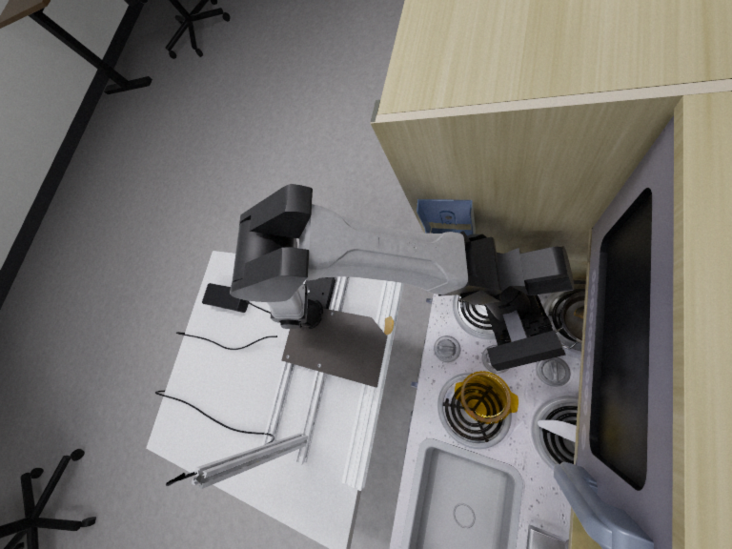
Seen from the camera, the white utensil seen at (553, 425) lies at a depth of 21 in.
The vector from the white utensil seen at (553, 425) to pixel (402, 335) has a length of 31 in.
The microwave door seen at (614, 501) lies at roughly 9 in from the camera.
